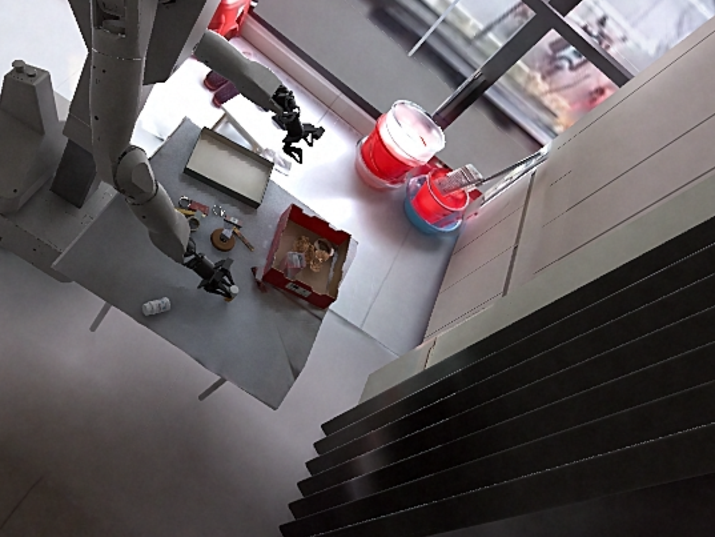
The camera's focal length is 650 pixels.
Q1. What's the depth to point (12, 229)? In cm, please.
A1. approx. 220 centimetres

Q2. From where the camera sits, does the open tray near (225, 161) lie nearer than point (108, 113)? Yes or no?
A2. no

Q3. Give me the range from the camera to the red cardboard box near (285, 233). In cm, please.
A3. approx. 239 centimetres

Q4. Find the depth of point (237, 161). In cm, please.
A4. approx. 242 centimetres

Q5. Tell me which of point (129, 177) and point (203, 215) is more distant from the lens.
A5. point (203, 215)

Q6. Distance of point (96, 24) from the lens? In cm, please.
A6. approx. 140 centimetres

